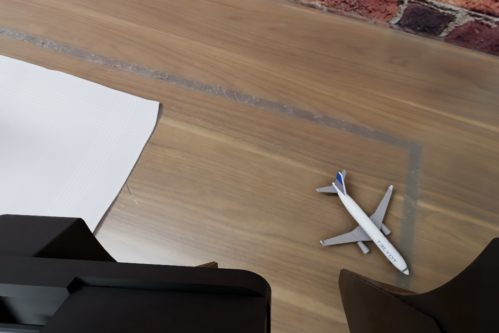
How much must you move, and which ways, to put your fingers on pixel (416, 112)? Roughly is fine. Reply in plain English. Approximately 22 cm right, 1 cm up and 33 cm forward.
Distance the end effector must still advance to come level with pixel (130, 197)? Roughly is fine. Reply in plain English. Around 17 cm to go.
Operator check: pixel (481, 149) left or right of TCP? Reply in plain English. Should be right.
